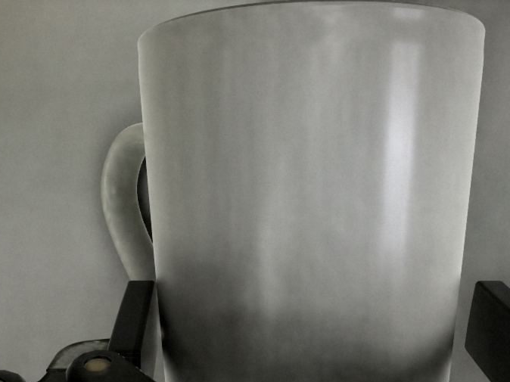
The lateral and vertical move bringing the gripper in line with the spot at [112, 103] is 2.5 inches left and 1.8 inches up.
To line the gripper up with the spot at [115, 50], it should move 2.4 inches left and 2.5 inches up.
The TCP must translate sideways to align with the spot at [5, 100], by 4.1 inches left.
The camera depth at the spot at [115, 50] is 8.2 inches.
